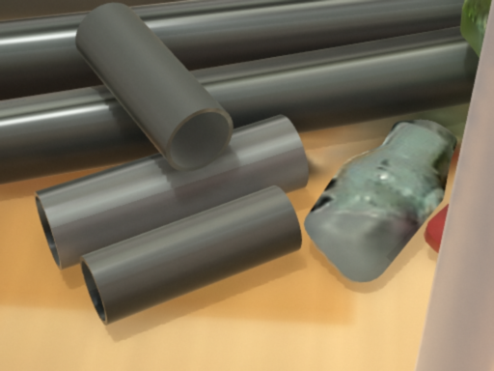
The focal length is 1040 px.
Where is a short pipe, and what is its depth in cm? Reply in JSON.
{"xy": [148, 283], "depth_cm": 37.4}
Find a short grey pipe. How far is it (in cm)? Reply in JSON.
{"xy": [128, 70], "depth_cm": 40.4}
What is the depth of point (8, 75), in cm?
46.6
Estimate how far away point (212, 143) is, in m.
0.404
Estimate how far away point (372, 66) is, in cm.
44.7
